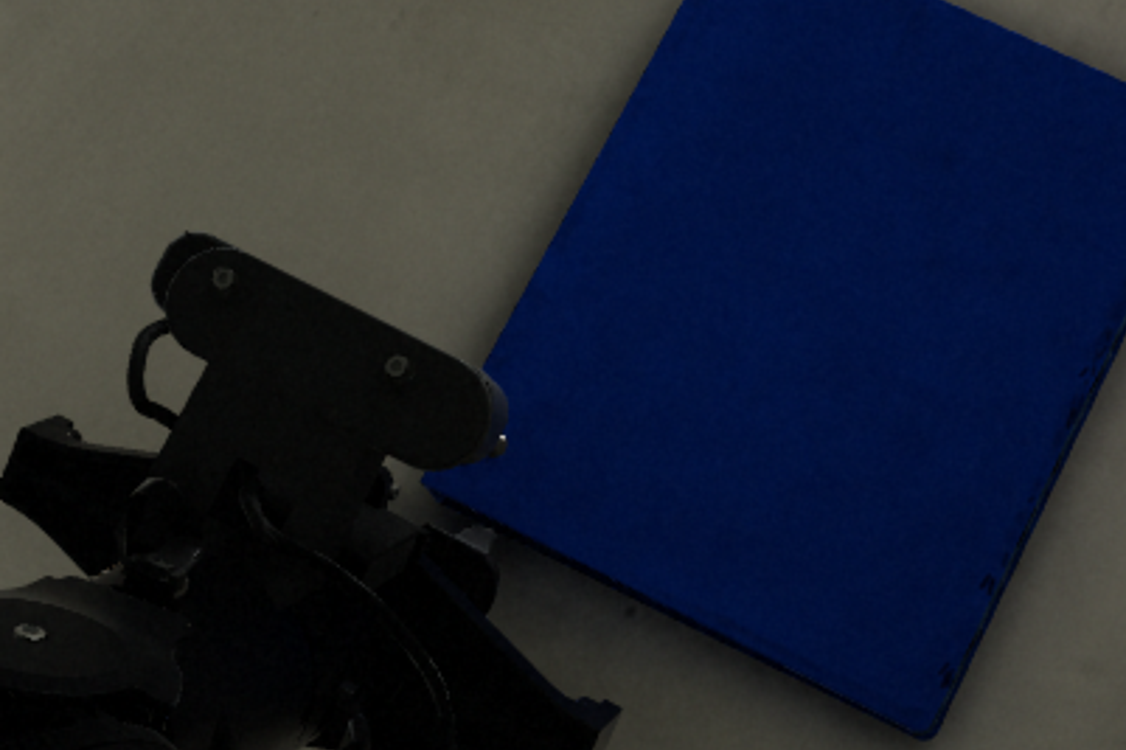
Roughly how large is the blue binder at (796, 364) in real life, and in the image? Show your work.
Actual size: about 19.0 cm
Opposite edges: (673, 617), (971, 11)
Size in the image = sqrt((971 - 673)^2 + (617 - 11)^2) = 675 px
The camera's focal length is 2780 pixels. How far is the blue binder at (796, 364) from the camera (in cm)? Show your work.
Distance from the camera = focal length * actual size / size in the image = 2780 * 19.0 / 675 = 78.3 cm
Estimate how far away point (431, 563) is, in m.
0.67
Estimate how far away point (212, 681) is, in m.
0.57
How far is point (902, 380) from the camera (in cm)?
75.4
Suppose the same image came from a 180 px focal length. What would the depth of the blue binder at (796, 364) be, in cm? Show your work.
Distance from the camera = focal length * actual size / size in the image = 180 * 19.0 / 675 = 5.1 cm
